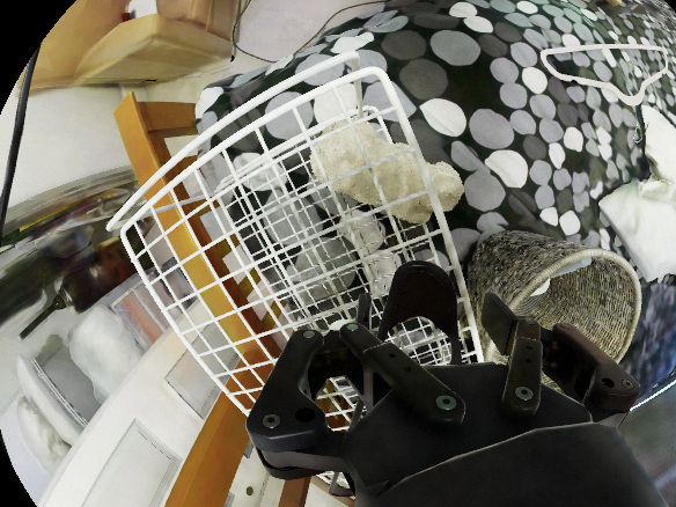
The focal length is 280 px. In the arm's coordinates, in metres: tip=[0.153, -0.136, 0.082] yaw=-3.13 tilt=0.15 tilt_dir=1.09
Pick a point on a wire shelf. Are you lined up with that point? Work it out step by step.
Wire shelf: pixel (391, 95)
Spot straight below the gripper: (424, 292)
Gap right in the picture ~ -0.024 m
Gap up in the picture ~ 0.124 m
Picture right, in the arm's axes = (cos(yaw), sin(yaw)) = (cos(-3.13), sin(-3.13)) = (-1.000, -0.012)
Picture up, in the arm's axes = (-sin(yaw), cos(yaw)) = (0.012, -1.000)
Move = gap right * picture right + gap up * picture up = -0.024 * (-1.000, -0.012) + 0.124 * (0.012, -1.000) = (0.025, -0.124) m
Goal = tip + move = (0.153, -0.136) + (0.025, -0.124) = (0.178, -0.260) m
Length of the move = sqrt(0.025**2 + (-0.124)**2) = 0.126 m
Lined up (within 0.02 m)? 0.126 >= 0.02, so no
